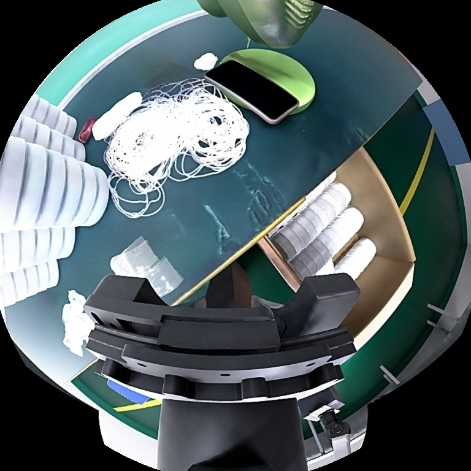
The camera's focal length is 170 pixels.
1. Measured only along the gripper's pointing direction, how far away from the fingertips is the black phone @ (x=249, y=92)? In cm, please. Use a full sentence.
Moving straight along its axis, the tool tip reaches the level of the black phone @ (x=249, y=92) after 19.3 centimeters.
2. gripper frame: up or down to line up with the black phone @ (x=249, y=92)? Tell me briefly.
You'd move up.
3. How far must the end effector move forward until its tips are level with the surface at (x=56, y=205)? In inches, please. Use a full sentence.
The fingertips would draw level with the surface at (x=56, y=205) after a forward move of 1.3 inches.
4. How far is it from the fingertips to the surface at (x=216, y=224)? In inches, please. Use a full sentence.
The distance separating the surface at (x=216, y=224) from the fingertips is 5.1 inches.
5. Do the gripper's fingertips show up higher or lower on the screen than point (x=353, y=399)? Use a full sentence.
The gripper's fingertips are higher in the image.
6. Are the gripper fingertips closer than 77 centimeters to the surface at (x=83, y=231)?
Yes
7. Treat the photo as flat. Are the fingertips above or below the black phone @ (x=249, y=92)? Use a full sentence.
The fingertips appear below the black phone @ (x=249, y=92) in the photo.
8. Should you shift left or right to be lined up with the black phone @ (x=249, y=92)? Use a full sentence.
Compared with the jaws, the black phone @ (x=249, y=92) is off to the right.
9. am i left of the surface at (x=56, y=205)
No
